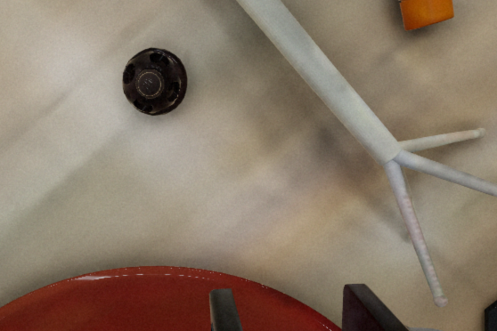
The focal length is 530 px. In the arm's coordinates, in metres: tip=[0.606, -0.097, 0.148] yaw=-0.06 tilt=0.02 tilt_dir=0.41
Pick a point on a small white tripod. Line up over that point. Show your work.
Small white tripod: at (369, 125)
Where the gripper would land: (245, 231)
Gap right in the image ~ 0.044 m
Gap up in the image ~ 0.052 m
Image right, in the arm's axes = (cos(yaw), sin(yaw)) = (cos(-0.06), sin(-0.06)) = (0.998, -0.060)
Image up, in the arm's axes = (-sin(yaw), cos(yaw)) = (0.060, 0.998)
Move = gap right * image right + gap up * image up = 0.044 * (0.998, -0.060) + 0.052 * (0.060, 0.998) = (0.047, 0.049) m
Target = tip + move = (0.606, -0.097) + (0.047, 0.049) = (0.653, -0.048) m
Distance to move = sqrt(0.047**2 + 0.049**2) = 0.068 m
Lined up before moving (within 0.02 m)? 0.068 >= 0.02, so no
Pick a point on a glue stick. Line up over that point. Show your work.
Glue stick: at (420, 6)
Where the gripper would land: (245, 231)
Gap right in the image ~ 0.070 m
Gap up in the image ~ 0.096 m
Image right, in the arm's axes = (cos(yaw), sin(yaw)) = (cos(-0.06), sin(-0.06)) = (0.998, -0.060)
Image up, in the arm's axes = (-sin(yaw), cos(yaw)) = (0.060, 0.998)
Move = gap right * image right + gap up * image up = 0.070 * (0.998, -0.060) + 0.096 * (0.060, 0.998) = (0.076, 0.092) m
Target = tip + move = (0.606, -0.097) + (0.076, 0.092) = (0.682, -0.005) m
Distance to move = sqrt(0.076**2 + 0.092**2) = 0.119 m
Lined up before moving (within 0.02 m)? 0.119 >= 0.02, so no
